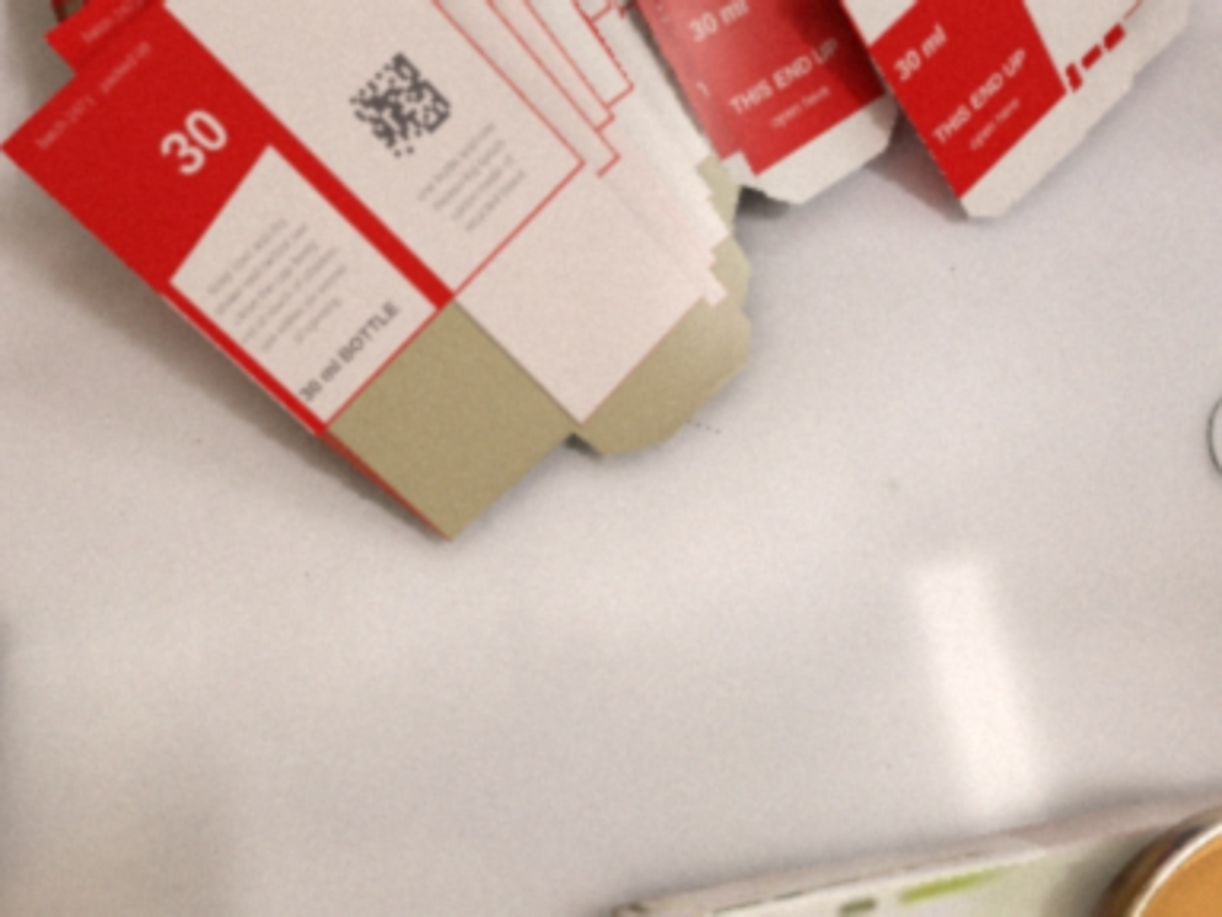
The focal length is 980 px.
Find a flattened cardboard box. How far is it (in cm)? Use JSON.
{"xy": [428, 214], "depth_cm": 27.4}
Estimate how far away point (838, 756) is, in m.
0.283
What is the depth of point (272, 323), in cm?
26.6
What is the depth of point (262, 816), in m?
0.264
